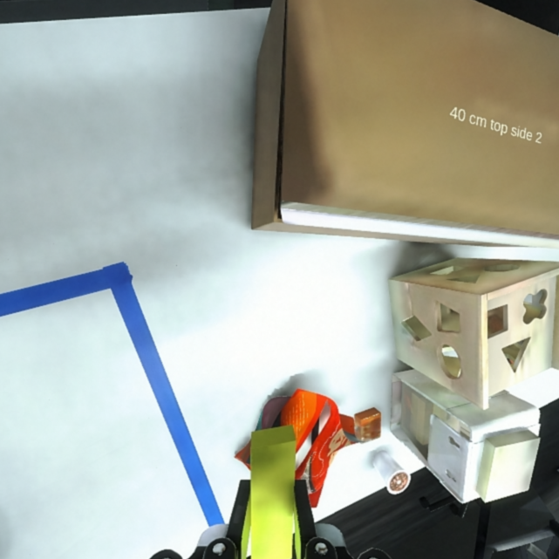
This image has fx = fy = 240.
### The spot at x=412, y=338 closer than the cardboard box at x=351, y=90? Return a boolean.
false

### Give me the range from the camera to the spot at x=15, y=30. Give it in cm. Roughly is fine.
Around 24 centimeters.

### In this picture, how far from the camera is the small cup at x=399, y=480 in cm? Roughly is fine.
Estimated at 39 centimeters.

